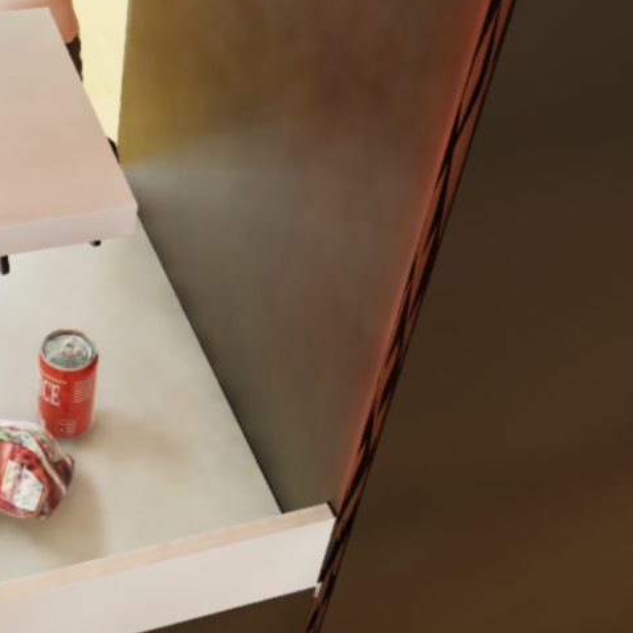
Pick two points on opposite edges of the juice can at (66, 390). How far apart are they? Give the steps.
Actual size ≈ 11.1 cm
Edges: (65, 438), (68, 328)
Size in the image = √((68 - 65)² + (438 - 328)²) = 110 px
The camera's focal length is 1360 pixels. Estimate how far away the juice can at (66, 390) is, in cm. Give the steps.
Depth = focal length · actual size / size in the image = 1360 · 11.1 / 110 = 137.2 cm
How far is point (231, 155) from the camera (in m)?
1.27
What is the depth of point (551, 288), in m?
1.05
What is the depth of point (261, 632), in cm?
128.2
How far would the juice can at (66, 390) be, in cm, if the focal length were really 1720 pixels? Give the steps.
Depth = focal length · actual size / size in the image = 1720 · 11.1 / 110 = 173.6 cm
